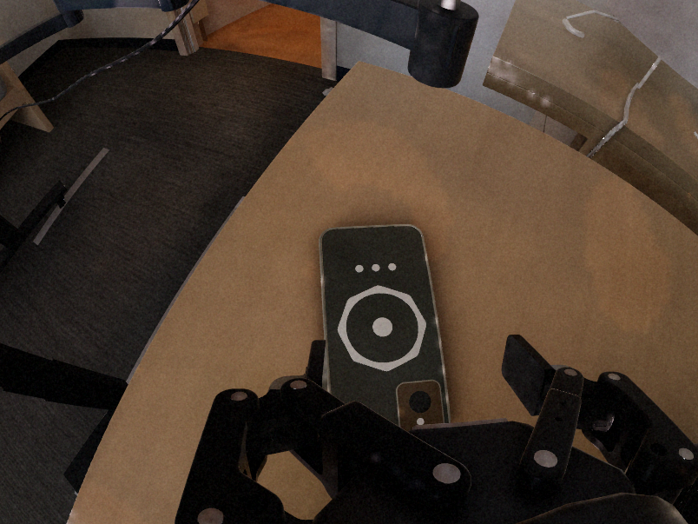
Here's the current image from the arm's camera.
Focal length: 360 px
Please check if the fingers are aligned to the surface at (281, 228) within 0.04 m.
no

Is the surface at (234, 298) at a distance of less than 0.08 m from the tips of the gripper fingers?
no

For this image, determine the depth of the surface at (281, 228).
Looking through the camera, the surface at (281, 228) is about 0.262 m away.

